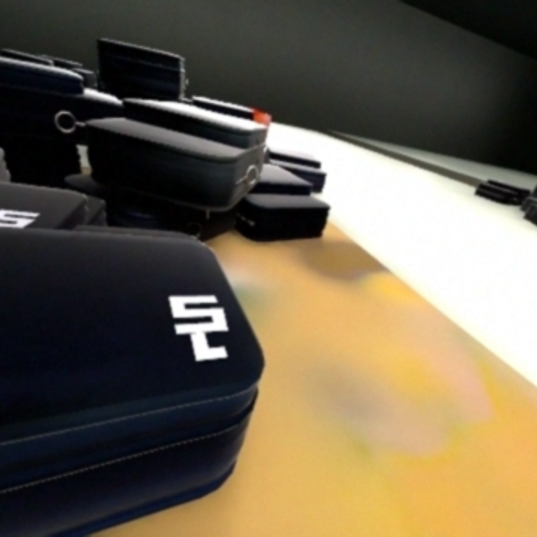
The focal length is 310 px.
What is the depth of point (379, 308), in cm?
31.1
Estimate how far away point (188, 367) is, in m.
0.110
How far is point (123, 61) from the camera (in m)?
0.508
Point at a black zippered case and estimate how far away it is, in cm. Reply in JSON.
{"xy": [223, 158], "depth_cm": 24.1}
